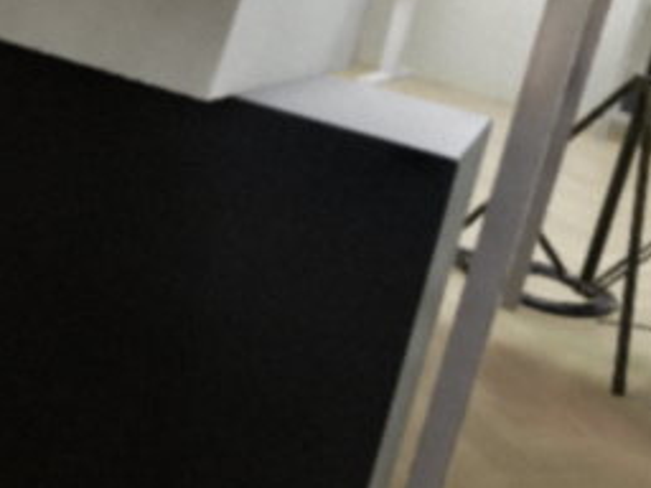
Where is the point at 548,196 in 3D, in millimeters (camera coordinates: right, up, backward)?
(353, 79, -1559)

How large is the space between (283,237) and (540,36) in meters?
0.357

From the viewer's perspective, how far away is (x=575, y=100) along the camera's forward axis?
1.509 metres

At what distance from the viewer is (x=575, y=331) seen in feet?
5.292

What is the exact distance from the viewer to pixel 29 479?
2.236 ft

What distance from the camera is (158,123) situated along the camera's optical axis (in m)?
0.584

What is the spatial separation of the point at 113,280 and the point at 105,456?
0.420ft

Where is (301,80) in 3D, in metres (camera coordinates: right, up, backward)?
(-0.018, 0.120, -0.684)

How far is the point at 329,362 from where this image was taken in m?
0.593

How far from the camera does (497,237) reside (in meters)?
0.867

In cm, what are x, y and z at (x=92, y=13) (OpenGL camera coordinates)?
(-14.2, 14.0, -55.4)

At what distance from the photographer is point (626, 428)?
131.5 cm

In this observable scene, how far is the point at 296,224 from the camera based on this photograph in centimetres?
57.6

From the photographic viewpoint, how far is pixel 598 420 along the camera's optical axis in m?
1.315

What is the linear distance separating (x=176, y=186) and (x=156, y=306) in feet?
0.272

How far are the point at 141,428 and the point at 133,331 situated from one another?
6.8cm
